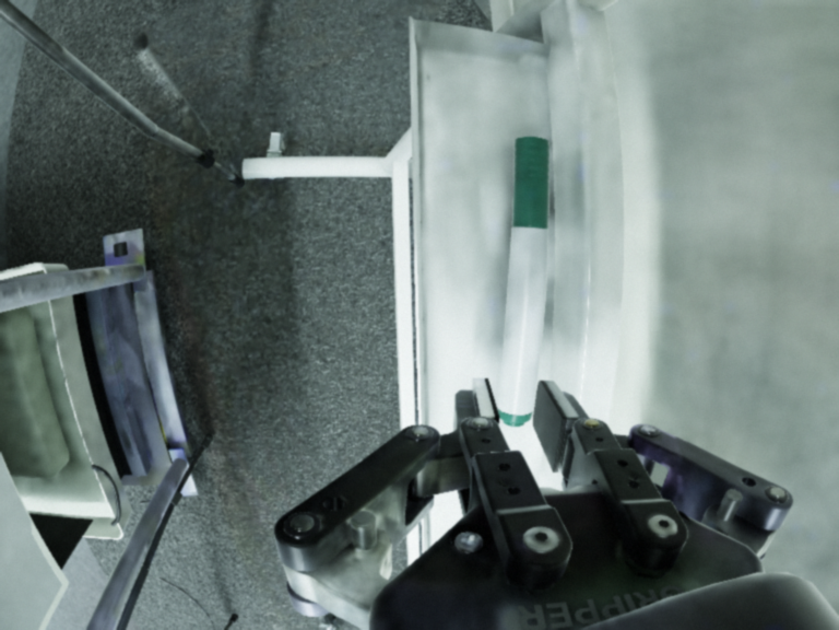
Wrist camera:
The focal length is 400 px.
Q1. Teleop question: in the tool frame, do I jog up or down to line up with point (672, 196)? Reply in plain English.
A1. Shift up.

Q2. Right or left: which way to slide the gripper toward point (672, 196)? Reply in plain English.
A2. That's right.

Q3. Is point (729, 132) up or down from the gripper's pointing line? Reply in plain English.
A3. Go up.

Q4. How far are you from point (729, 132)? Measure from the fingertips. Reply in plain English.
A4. Looks like 40.3 cm.

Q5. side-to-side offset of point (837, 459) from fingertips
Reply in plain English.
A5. Close to 34.4 cm right.

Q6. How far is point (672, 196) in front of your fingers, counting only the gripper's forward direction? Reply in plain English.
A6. 29.3 cm from the fingertips.

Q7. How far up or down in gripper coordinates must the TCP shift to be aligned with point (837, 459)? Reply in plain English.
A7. Go 10.3 cm down.

